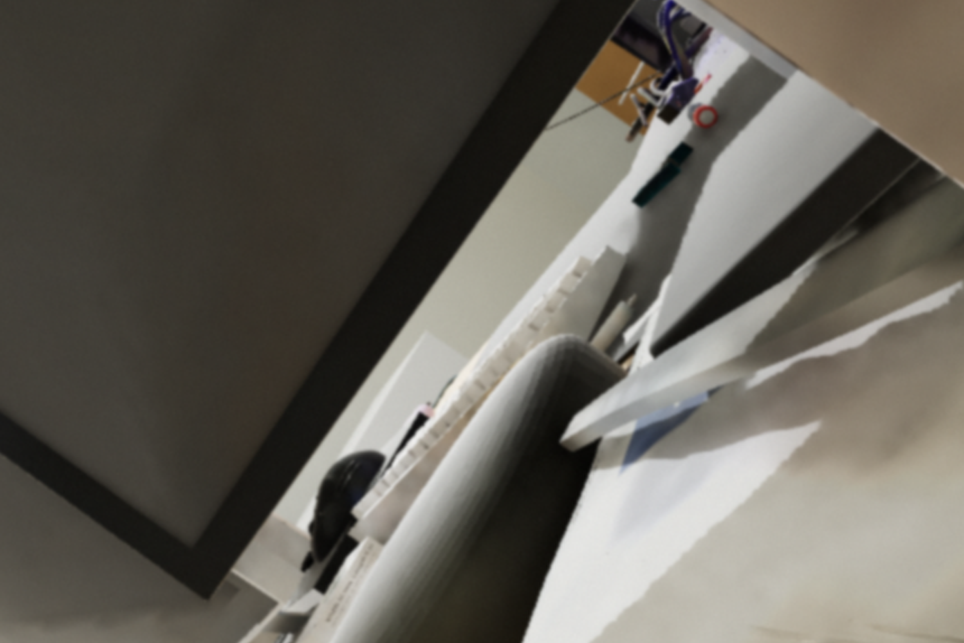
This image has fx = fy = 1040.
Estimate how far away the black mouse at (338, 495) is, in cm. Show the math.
True size ~ 11.2 cm
Opposite edges: (310, 540), (369, 449)
Size in the image = sqrt((369 - 310)**2 + (540 - 449)**2) = 108 px
Distance from the camera = focal length * true size / size in the image = 1040 * 11.2 / 108 = 107.9 cm
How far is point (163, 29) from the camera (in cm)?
24.5
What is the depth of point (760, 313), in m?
0.24
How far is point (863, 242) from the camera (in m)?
0.21
